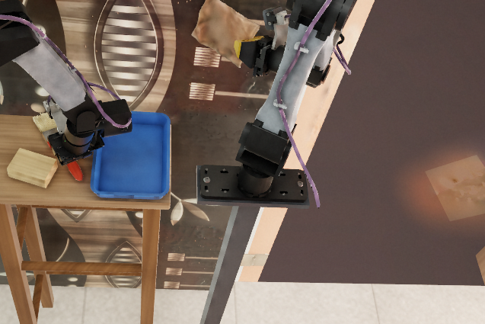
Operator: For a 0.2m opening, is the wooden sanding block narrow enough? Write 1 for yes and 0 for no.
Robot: 1
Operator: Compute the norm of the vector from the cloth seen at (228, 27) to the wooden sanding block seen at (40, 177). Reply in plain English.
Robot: Around 0.51m.
